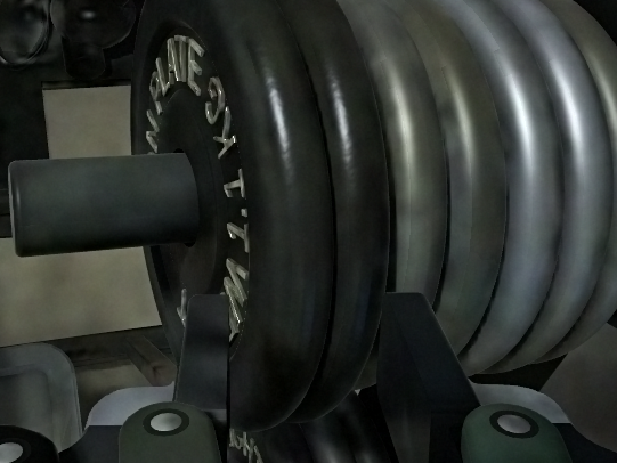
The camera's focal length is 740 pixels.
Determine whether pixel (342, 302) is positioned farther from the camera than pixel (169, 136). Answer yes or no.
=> No.
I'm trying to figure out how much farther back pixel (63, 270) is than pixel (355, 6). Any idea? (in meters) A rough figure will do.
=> About 1.05 m.
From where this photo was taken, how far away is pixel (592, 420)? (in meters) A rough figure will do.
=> About 1.47 m.
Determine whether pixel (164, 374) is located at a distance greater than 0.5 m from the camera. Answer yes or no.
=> Yes.
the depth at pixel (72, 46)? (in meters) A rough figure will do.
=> About 1.33 m.
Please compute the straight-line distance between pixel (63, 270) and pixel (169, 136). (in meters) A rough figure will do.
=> About 1.10 m.
